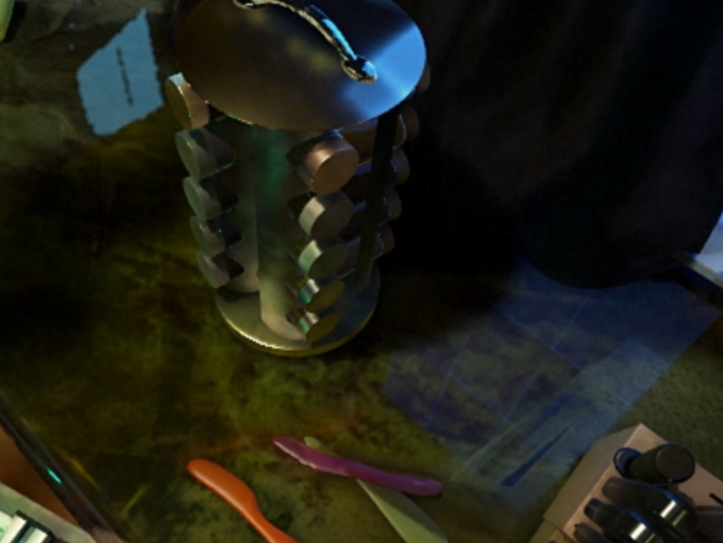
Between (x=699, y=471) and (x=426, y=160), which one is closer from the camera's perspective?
(x=699, y=471)

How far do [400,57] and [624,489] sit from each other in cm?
31.9

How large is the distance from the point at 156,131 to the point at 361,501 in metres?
0.546

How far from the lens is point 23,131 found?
34.07 inches

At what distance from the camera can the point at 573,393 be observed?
2.386ft

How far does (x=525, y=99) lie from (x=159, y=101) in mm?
503

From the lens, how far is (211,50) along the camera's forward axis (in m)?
0.474

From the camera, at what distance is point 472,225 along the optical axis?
814mm

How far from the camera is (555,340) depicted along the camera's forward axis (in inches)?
29.99

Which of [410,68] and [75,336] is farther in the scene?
[75,336]

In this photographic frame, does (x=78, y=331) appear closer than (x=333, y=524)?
No

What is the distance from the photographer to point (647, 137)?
66.7 centimetres

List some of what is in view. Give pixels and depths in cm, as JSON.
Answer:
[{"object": "orange knife", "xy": [197, 467], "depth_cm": 63.9}]

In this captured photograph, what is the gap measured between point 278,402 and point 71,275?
11.13 inches

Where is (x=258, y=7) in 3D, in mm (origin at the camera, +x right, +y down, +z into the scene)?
(-78, -201, 500)

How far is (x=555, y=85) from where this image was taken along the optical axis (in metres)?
0.693

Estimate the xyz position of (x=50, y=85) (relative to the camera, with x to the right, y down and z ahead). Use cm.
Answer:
(-44.0, -26.2, 91.9)

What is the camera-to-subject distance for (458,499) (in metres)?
0.653
